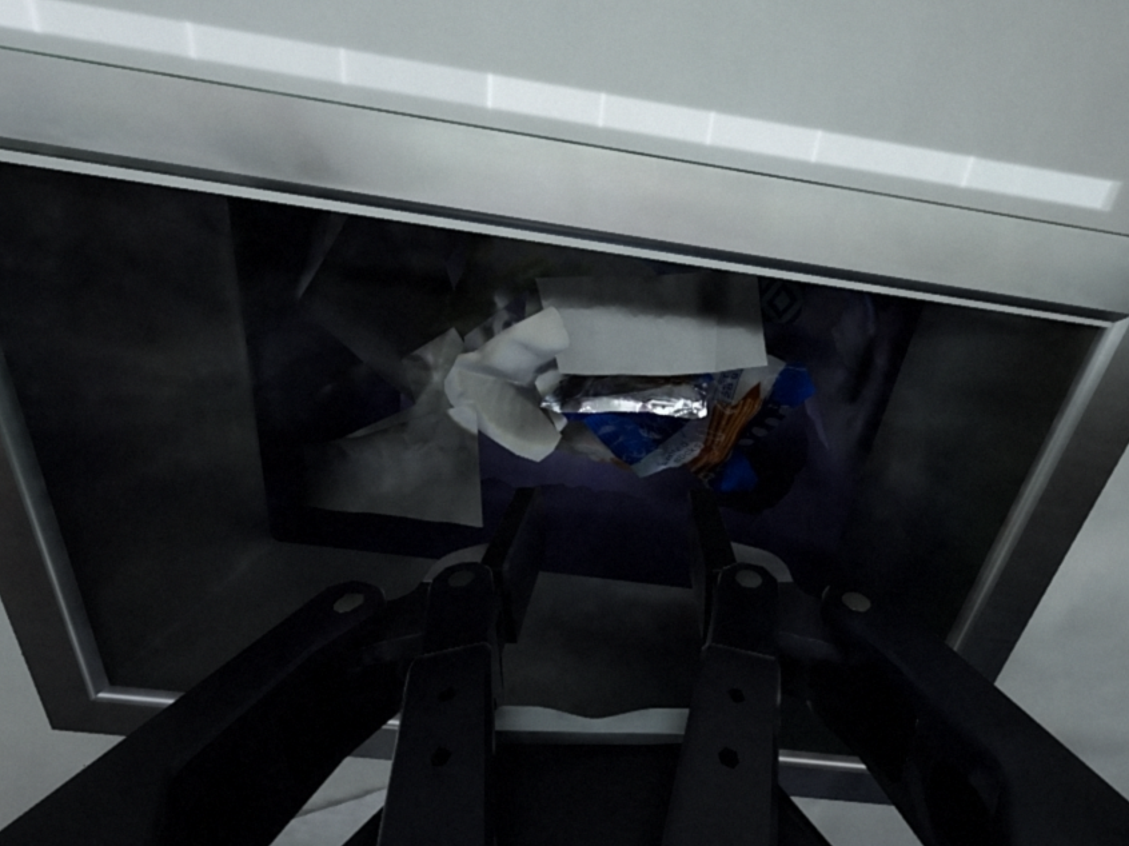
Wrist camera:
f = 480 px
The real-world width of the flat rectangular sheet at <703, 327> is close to 5.1 cm.
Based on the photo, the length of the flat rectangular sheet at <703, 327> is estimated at 10.6 cm.
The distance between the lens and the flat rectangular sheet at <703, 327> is 25.0 cm.
